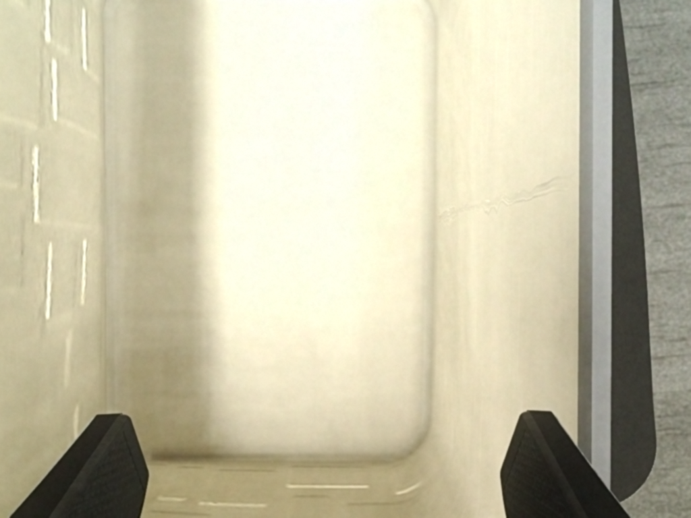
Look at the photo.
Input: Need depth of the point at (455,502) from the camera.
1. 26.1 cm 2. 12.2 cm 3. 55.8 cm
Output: 1
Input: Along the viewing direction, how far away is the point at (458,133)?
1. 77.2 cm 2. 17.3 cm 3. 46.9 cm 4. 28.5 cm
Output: 4
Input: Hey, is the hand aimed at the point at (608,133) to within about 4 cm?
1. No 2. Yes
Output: 1
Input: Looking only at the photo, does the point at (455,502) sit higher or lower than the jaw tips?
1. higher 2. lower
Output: 2
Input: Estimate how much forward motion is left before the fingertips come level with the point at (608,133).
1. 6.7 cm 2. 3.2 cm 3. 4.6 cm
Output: 1
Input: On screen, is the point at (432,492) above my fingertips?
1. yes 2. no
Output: 2
